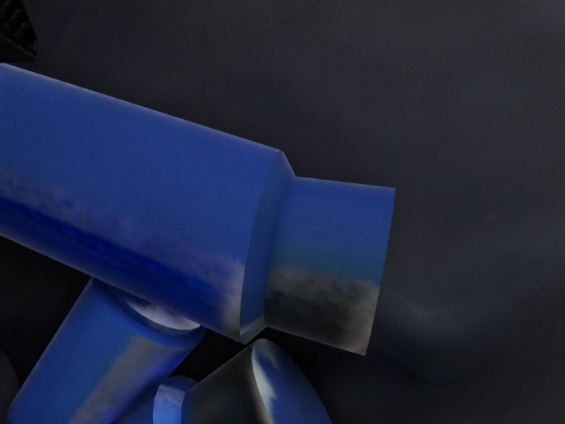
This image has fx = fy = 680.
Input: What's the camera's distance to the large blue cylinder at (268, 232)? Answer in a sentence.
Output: It's roughly 24.6 centimetres from the lens.
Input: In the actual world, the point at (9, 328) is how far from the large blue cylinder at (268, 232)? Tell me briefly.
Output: Somewhere around 15.9 centimetres.
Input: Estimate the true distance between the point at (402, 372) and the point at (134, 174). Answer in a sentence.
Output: My estimate is 16.0 centimetres.
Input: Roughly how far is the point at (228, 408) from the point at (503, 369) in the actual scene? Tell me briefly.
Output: Roughly 13.5 centimetres.
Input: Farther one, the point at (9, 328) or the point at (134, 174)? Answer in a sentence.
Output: The point at (9, 328) is further away.
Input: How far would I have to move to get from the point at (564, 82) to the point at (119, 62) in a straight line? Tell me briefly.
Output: About 19.6 centimetres, straight-line.
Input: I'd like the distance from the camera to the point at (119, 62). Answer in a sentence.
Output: I'd estimate 30.3 centimetres.
